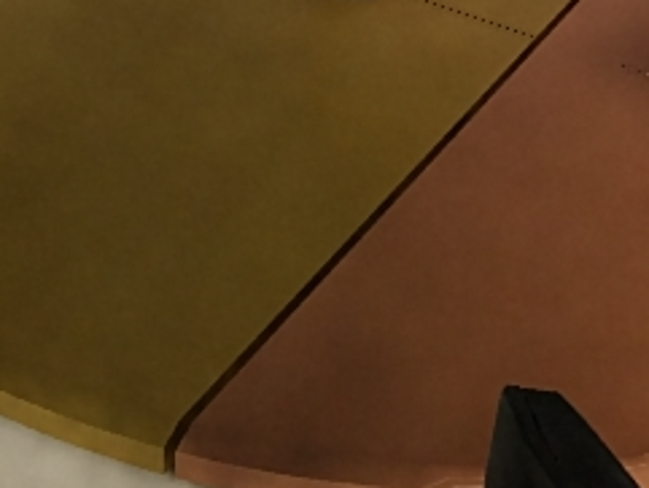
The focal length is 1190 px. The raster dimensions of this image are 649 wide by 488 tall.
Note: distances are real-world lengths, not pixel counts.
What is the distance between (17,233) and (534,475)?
9.3cm

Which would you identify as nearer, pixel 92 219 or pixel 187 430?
pixel 187 430

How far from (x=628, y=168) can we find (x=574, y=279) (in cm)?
2.9

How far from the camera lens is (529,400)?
0.106m

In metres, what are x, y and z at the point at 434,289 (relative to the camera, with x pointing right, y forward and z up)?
(0.015, 0.164, -0.006)

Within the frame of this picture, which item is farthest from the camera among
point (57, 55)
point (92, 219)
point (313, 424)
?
point (57, 55)

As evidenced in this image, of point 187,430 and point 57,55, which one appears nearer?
point 187,430

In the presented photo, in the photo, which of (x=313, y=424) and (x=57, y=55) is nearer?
(x=313, y=424)

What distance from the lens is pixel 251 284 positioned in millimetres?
161

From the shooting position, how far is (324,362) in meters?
0.152

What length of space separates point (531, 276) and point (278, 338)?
0.037m

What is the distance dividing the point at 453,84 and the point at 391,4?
27 mm

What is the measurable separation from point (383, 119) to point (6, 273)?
6.7 cm

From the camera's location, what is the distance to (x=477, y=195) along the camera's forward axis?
18.0 cm

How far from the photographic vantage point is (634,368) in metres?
0.156

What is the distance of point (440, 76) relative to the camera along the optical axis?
0.669 feet

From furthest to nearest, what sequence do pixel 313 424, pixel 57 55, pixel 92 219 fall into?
1. pixel 57 55
2. pixel 92 219
3. pixel 313 424

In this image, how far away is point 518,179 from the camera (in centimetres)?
18.4

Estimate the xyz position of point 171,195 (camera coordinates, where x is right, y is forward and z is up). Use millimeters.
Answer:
(-23, 174, 7)

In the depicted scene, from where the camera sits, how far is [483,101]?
0.202 m

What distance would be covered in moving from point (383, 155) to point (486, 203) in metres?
0.018

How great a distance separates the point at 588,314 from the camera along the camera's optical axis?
0.163m

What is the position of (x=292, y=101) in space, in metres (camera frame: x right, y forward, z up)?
(-0.005, 0.195, 0.023)
